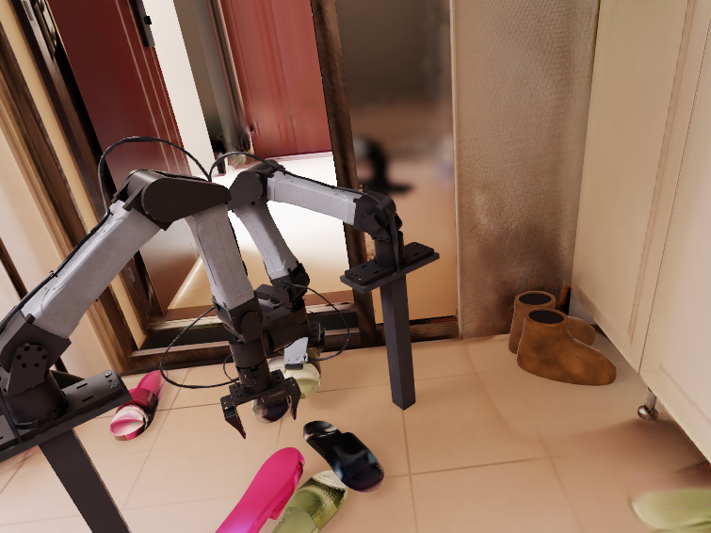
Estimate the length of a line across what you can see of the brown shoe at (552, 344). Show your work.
Physical span ≈ 20.4 cm
Edges: (520, 338), (603, 354)
Span in pixels = √((603 - 520)² + (354 - 338)²) = 85 px
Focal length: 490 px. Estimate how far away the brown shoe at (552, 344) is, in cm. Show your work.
Depth = focal length · physical span / span in pixels = 490 · 20.4 / 85 = 117.6 cm
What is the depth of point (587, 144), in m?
1.19
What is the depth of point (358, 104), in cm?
114.7
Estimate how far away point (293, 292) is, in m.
1.12
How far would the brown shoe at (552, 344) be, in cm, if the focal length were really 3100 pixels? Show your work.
Depth = focal length · physical span / span in pixels = 3100 · 20.4 / 85 = 744.0 cm
